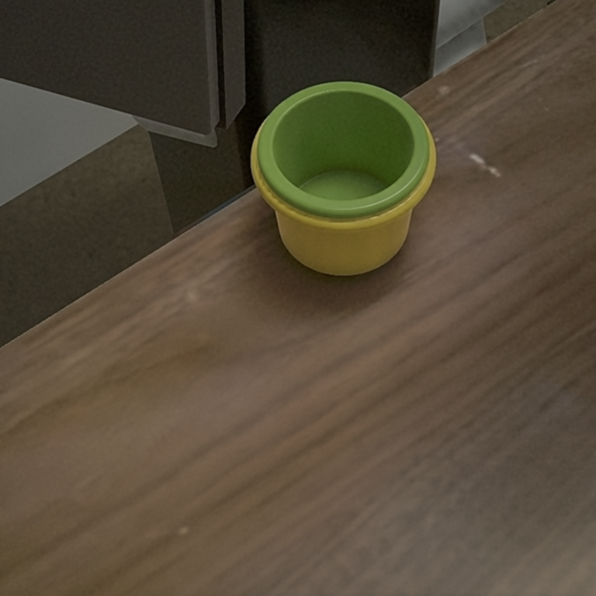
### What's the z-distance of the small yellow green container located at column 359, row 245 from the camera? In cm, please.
Approximately 32 cm.

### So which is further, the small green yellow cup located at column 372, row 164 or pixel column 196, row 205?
Pixel column 196, row 205.

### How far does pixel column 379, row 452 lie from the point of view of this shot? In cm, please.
Approximately 30 cm.

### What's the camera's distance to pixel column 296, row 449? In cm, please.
Approximately 30 cm.

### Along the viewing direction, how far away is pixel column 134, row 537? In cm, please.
Approximately 29 cm.

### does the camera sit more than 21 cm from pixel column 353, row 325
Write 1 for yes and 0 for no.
1

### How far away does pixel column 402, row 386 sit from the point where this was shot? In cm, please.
Approximately 31 cm.

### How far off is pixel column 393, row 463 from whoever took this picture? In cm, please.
Approximately 30 cm.

